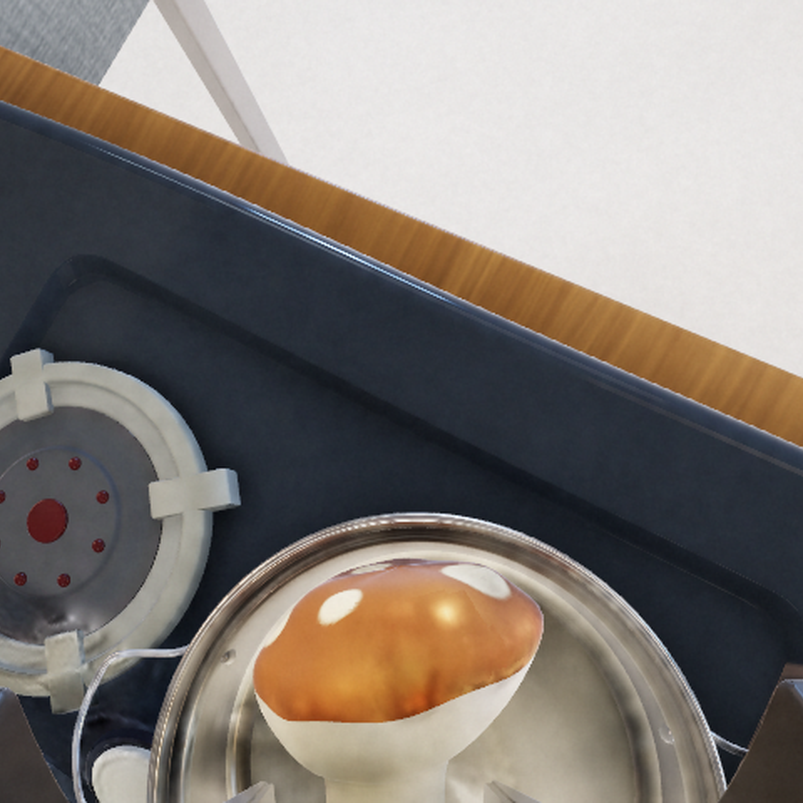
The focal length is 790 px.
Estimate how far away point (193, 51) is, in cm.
47.7
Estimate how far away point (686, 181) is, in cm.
91.8
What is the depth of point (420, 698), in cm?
11.8
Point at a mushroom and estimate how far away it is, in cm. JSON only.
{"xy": [343, 683], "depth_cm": 11.9}
